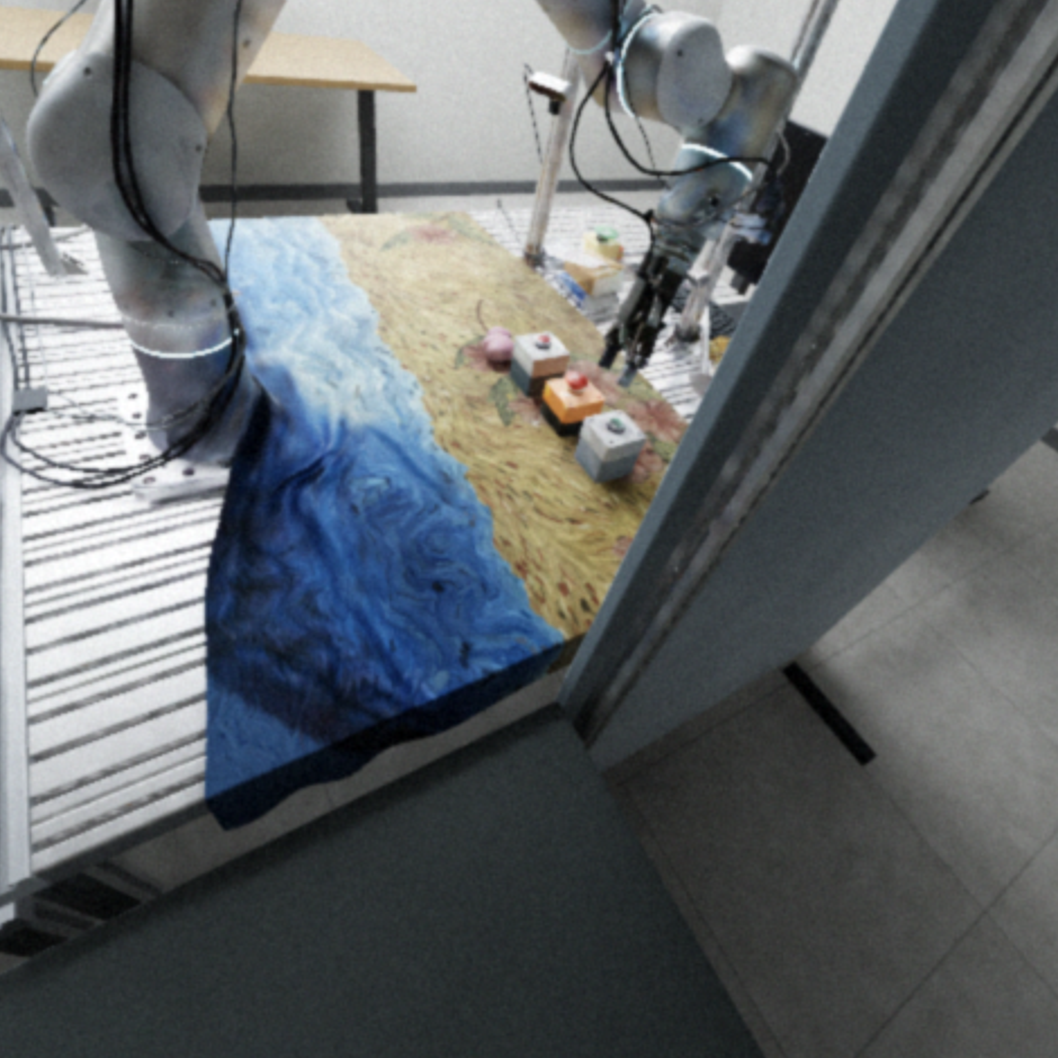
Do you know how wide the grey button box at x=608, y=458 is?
around 0.116 meters
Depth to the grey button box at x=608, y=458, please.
around 0.852 meters
